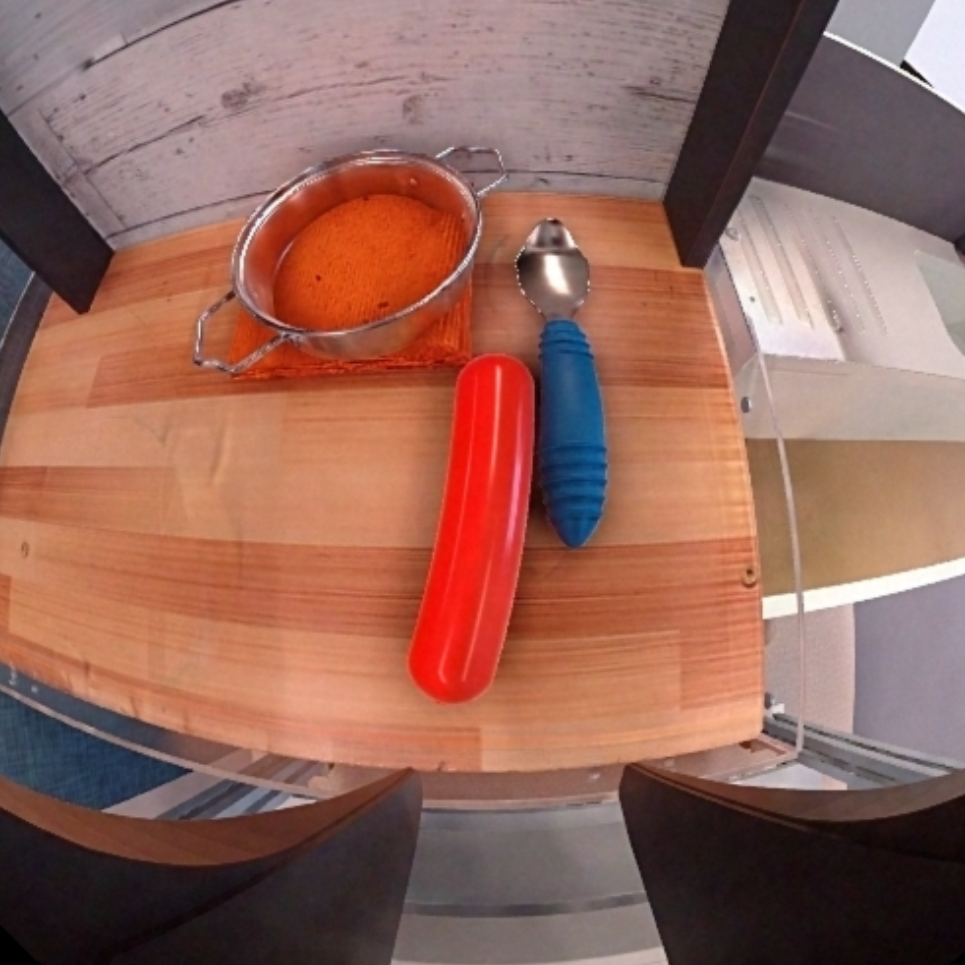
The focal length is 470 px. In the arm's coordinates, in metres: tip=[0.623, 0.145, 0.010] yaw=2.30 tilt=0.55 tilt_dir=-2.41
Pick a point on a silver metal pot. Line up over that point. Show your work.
Silver metal pot: at (264, 228)
Where the gripper would land: (514, 726)
Error right in the image ≈ -0.102 m
Error up in the image ≈ 0.182 m
Image right, in the arm's axes = (cos(yaw), sin(yaw)) = (cos(2.30), sin(2.30)) = (-0.666, 0.746)
Image up, in the arm's axes = (-sin(yaw), cos(yaw)) = (-0.746, -0.666)
Move = error right · image right + error up · image up = -0.102 · (-0.666, 0.746) + 0.182 · (-0.746, -0.666) = (-0.068, -0.197) m
New position = tip + move = (0.623, 0.145) + (-0.068, -0.197) = (0.555, -0.052) m
Length of the move = √((-0.068)² + (-0.197)²) = 0.208 m
Already lined up (within 0.02 m)? 0.208 ≥ 0.02, so no
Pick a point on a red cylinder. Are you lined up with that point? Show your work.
Red cylinder: at (449, 624)
Where the gripper would land: (514, 726)
Error right in the image ≈ -0.019 m
Error up in the image ≈ 0.036 m
Image right, in the arm's axes = (cos(yaw), sin(yaw)) = (cos(2.30), sin(2.30)) = (-0.666, 0.746)
Image up, in the arm's axes = (-sin(yaw), cos(yaw)) = (-0.746, -0.666)
Move = error right · image right + error up · image up = -0.019 · (-0.666, 0.746) + 0.036 · (-0.746, -0.666) = (-0.014, -0.038) m
New position = tip + move = (0.623, 0.145) + (-0.014, -0.038) = (0.609, 0.107) m
Length of the move = √((-0.014)² + (-0.038)²) = 0.040 m
Lined up (within 0.02 m)? 0.040 ≥ 0.02, so no
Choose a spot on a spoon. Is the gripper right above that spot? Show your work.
Spoon: at (570, 490)
Where the gripper would land: (514, 726)
Error right in the image ≈ 0.018 m
Error up in the image ≈ 0.077 m
Image right, in the arm's axes = (cos(yaw), sin(yaw)) = (cos(2.30), sin(2.30)) = (-0.666, 0.746)
Image up, in the arm's axes = (-sin(yaw), cos(yaw)) = (-0.746, -0.666)
Move = error right · image right + error up · image up = 0.018 · (-0.666, 0.746) + 0.077 · (-0.746, -0.666) = (-0.069, -0.038) m
New position = tip + move = (0.623, 0.145) + (-0.069, -0.038) = (0.554, 0.107) m
Length of the move = √((-0.069)² + (-0.038)²) = 0.079 m
Lined up (within 0.02 m)? 0.079 ≥ 0.02, so no
